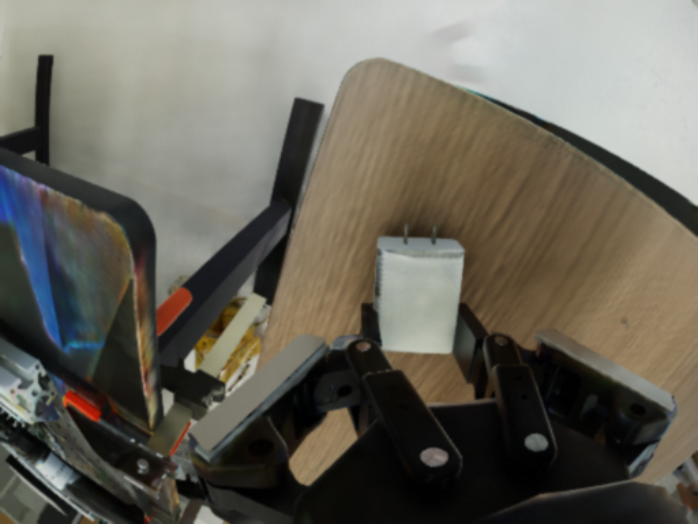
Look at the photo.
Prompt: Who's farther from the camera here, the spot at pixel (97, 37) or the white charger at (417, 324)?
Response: the spot at pixel (97, 37)

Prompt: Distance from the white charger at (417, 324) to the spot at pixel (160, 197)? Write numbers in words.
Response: one hundred six centimetres

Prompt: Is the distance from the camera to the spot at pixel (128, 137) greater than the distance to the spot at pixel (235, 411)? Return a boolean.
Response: true

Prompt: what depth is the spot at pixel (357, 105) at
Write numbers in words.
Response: fifteen centimetres

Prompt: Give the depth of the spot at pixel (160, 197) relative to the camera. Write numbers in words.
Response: ninety-nine centimetres

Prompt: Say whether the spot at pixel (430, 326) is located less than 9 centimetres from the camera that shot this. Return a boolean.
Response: false

